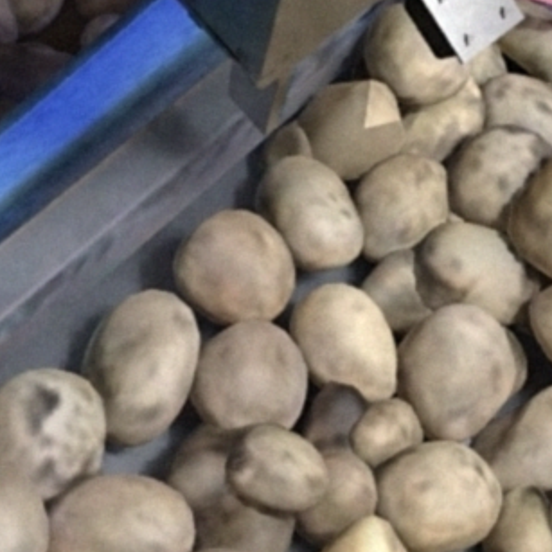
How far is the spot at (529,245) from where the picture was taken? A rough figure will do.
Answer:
Approximately 62 cm.
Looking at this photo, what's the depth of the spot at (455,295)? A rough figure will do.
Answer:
Approximately 63 cm.
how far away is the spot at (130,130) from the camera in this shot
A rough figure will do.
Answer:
Approximately 72 cm.
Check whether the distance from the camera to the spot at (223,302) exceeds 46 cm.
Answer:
Yes.
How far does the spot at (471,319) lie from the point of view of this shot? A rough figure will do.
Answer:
Approximately 60 cm.
